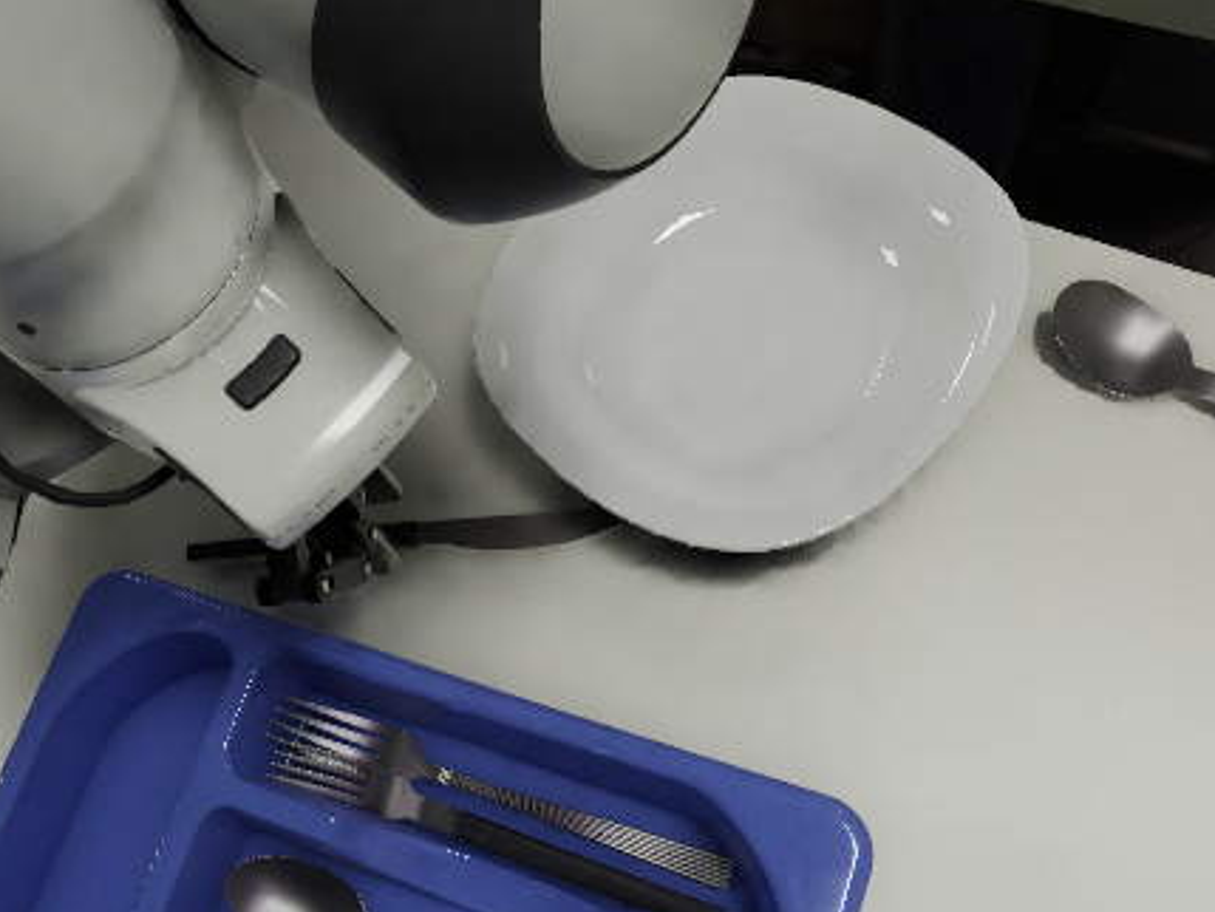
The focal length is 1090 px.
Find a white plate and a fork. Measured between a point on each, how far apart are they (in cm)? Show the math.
White plate: at (853, 273), depth ≈ 48.3 cm
Fork: at (400, 794), depth ≈ 46.1 cm
Offset across the image ≈ 30.3 cm
Depth offset = 48.3 - 46.1 = 2.2 cm
Distance = sqrt(offset across the image^2 + depth offset^2) = sqrt(30.3^2 + 2.2^2) = 30.4 cm
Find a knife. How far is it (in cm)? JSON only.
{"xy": [531, 525], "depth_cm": 48.8}
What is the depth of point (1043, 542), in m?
0.435
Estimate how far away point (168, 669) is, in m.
0.499
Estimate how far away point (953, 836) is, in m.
0.411
